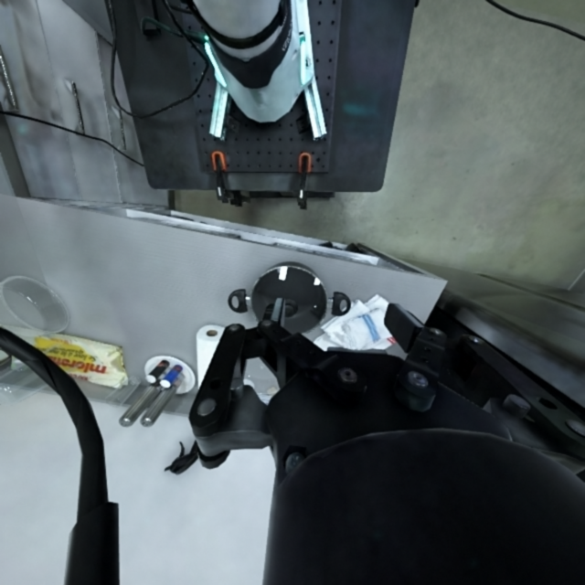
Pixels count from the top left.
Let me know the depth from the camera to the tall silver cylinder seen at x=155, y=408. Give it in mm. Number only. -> 706
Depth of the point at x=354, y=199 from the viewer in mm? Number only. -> 1370
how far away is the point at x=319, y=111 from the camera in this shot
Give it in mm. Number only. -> 381
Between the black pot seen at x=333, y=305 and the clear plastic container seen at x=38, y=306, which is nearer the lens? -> black pot
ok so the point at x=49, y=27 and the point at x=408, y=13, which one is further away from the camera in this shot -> point at x=49, y=27
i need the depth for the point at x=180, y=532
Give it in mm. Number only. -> 548
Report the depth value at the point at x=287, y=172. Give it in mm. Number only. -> 449
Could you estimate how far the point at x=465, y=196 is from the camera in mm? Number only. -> 1329
